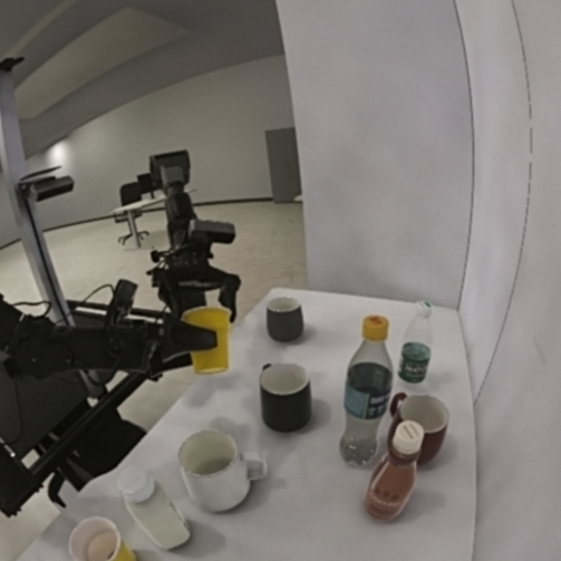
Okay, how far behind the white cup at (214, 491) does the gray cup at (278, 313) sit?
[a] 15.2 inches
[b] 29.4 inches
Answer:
[a]
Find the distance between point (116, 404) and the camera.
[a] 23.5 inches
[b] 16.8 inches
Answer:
[a]
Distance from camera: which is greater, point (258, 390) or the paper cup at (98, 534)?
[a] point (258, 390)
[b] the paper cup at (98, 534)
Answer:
[a]
